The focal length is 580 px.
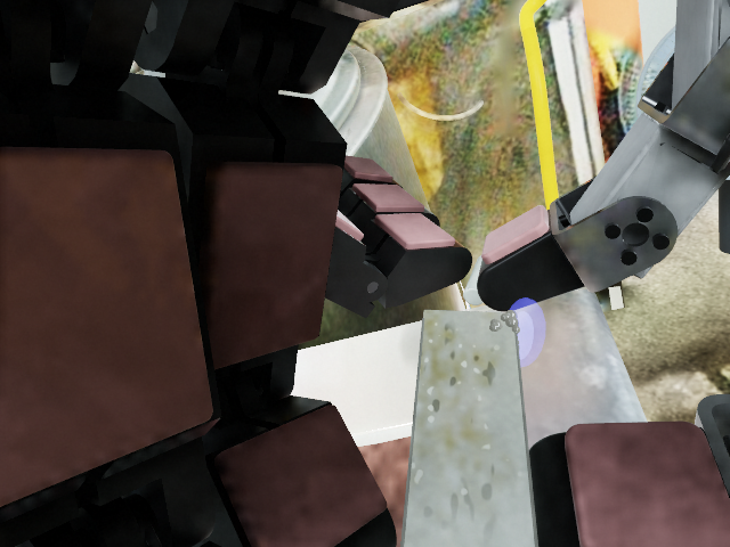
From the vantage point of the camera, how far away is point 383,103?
0.478 m

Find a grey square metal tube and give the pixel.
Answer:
(485, 396)

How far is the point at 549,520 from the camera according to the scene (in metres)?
0.088

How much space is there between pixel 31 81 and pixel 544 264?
13.3 centimetres

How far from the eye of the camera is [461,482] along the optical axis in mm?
95

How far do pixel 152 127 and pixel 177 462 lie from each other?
38 millimetres

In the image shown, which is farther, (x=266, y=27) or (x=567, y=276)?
(x=567, y=276)

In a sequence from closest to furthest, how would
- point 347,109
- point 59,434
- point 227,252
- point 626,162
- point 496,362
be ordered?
point 59,434 < point 227,252 < point 496,362 < point 626,162 < point 347,109

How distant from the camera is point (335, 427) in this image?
94 millimetres

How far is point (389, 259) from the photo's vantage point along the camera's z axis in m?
0.185

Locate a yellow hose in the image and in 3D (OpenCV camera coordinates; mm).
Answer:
(541, 101), at (217, -212, 713)

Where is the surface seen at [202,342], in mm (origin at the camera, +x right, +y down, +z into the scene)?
(-18, 8, 65)

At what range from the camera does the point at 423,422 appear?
0.347ft

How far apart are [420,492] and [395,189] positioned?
15.0cm

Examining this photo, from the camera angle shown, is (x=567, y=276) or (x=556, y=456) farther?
(x=567, y=276)

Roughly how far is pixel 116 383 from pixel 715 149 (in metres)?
0.136

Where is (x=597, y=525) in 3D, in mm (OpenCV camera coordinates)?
(32, 35, 80)

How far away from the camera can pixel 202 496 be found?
2.70 inches

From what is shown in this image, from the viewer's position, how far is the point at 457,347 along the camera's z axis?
0.121 m
